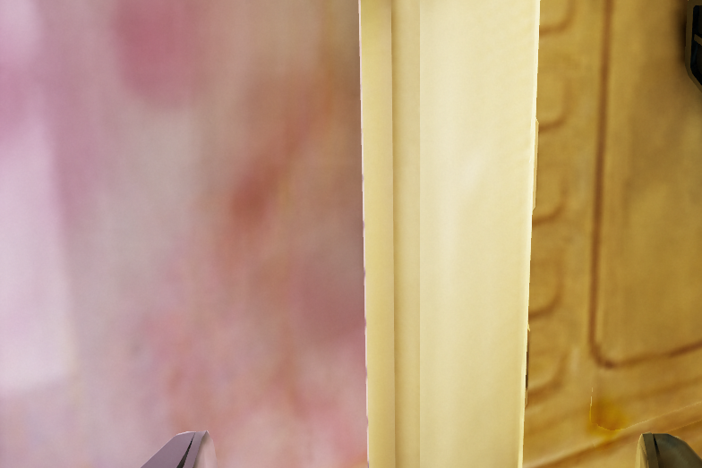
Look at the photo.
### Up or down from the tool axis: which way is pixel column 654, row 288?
Down

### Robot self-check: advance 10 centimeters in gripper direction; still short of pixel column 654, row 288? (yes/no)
No

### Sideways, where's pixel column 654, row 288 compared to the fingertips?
Right 3.6 centimeters

